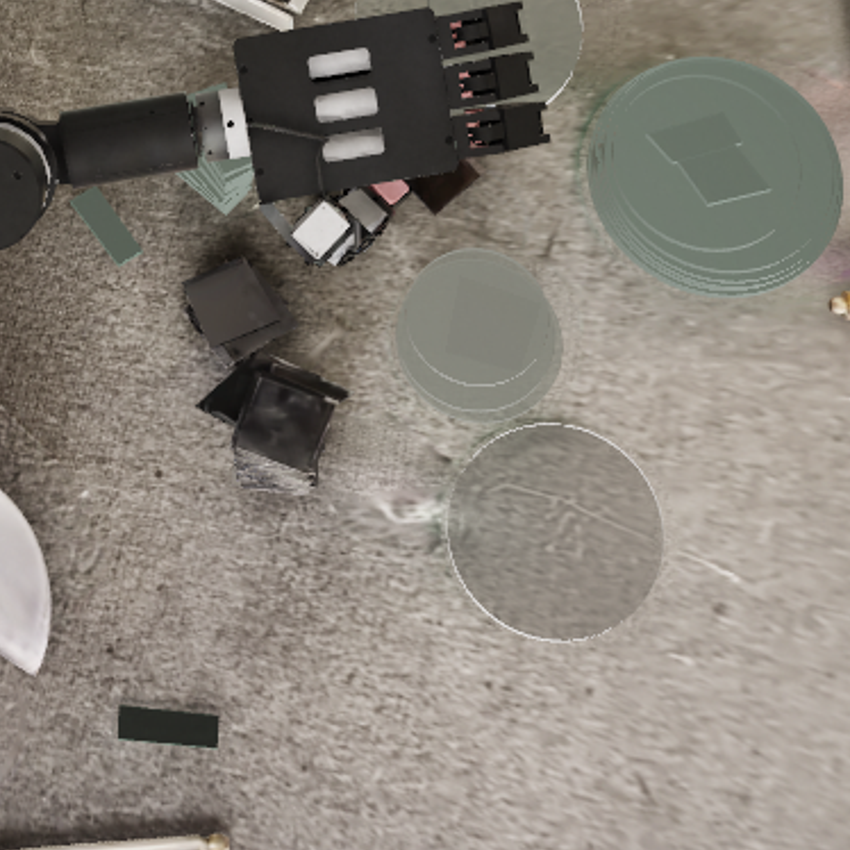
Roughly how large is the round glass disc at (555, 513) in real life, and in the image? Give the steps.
Actual size ≈ 14.4 cm
Edge pixels: (555, 425), (555, 640)
Size in pixels = 640 - 425 = 215 px
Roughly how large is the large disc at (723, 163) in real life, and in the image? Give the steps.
Actual size ≈ 13.7 cm
Edge pixels: (611, 163), (802, 163)
Size in pixels = 802 - 611 = 191 px
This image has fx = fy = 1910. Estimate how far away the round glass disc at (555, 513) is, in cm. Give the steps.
Distance = focal length · actual size / size in pixels = 1910 · 14.4 / 215 = 127.9 cm
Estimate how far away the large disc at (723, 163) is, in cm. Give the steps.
Distance = focal length · actual size / size in pixels = 1910 · 13.7 / 191 = 137.0 cm
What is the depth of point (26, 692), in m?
1.21
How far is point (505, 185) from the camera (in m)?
1.38
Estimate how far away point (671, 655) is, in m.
1.26
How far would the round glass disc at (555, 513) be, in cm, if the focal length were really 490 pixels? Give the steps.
Distance = focal length · actual size / size in pixels = 490 · 14.4 / 215 = 32.8 cm
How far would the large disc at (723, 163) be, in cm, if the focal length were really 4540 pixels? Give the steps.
Distance = focal length · actual size / size in pixels = 4540 · 13.7 / 191 = 325.6 cm
